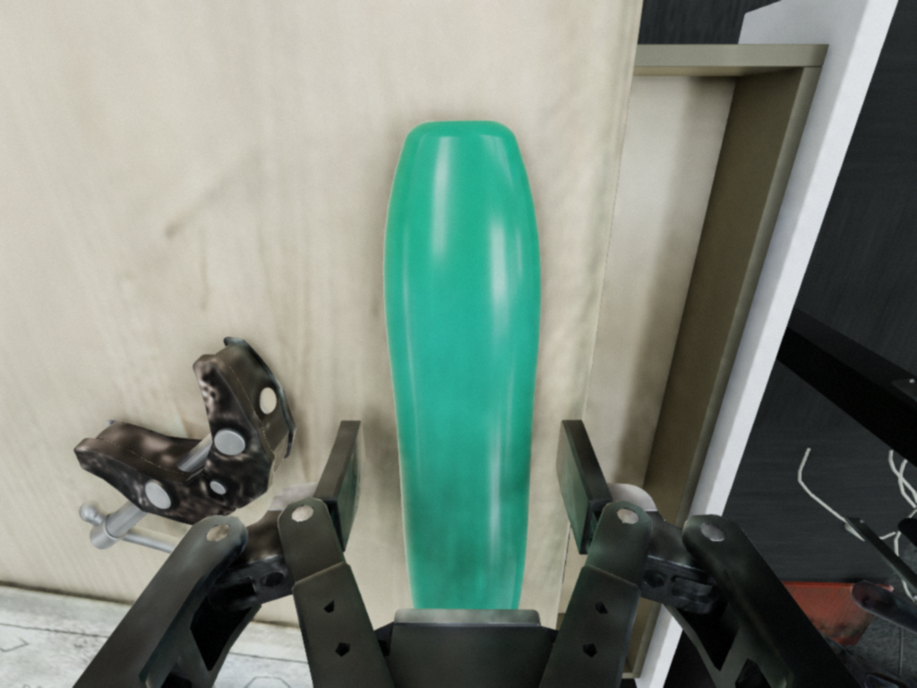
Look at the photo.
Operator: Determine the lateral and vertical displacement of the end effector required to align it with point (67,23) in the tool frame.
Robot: Approximately 10.1 cm left and 12.3 cm up.
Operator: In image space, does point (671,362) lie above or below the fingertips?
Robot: In the picture, point (671,362) is above the fingertips.
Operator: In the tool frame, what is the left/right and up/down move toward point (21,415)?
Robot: Roughly 16.4 cm left and 0.2 cm up.
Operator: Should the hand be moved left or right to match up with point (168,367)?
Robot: left
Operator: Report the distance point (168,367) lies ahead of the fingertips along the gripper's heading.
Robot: Around 0.7 cm to go.
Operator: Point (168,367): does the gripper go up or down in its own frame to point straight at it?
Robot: The gripper should go up.
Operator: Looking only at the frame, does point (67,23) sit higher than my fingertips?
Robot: Yes.
